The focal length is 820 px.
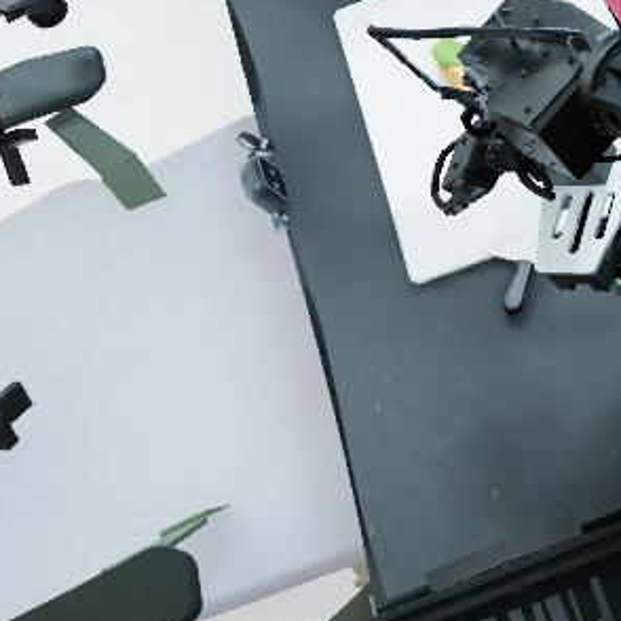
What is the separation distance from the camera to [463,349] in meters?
0.720

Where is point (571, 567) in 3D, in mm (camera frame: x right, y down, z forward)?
(196, 193, 601)

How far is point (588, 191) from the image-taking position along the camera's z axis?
491 millimetres

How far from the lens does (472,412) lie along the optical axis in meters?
0.695

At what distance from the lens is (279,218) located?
2.781 feet

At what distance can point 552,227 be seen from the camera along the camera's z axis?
499mm

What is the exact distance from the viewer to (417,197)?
0.791 meters

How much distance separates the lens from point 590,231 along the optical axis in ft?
1.565

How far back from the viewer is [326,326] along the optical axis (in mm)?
780

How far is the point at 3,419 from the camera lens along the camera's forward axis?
0.634 meters
